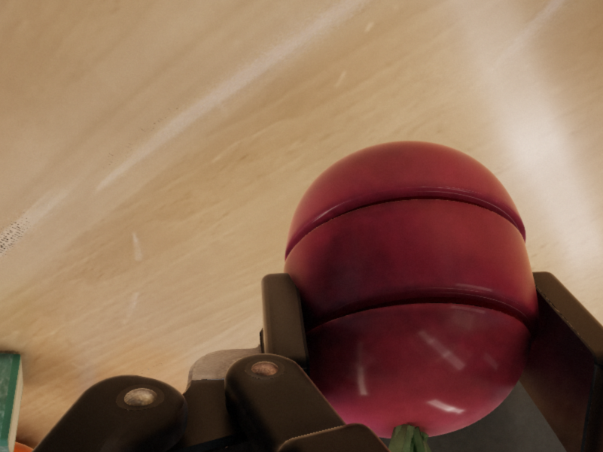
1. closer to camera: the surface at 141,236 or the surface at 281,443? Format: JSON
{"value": "surface at 281,443"}
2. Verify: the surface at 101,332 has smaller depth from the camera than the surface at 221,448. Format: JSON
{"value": false}
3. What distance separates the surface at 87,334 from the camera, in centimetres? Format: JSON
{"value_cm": 33.0}
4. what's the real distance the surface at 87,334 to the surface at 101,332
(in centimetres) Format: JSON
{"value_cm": 0.6}
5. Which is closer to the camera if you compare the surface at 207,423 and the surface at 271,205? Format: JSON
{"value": "surface at 207,423"}
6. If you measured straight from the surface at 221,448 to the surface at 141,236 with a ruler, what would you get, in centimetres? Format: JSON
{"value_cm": 17.2}
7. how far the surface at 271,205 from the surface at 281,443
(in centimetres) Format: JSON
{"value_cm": 16.8}
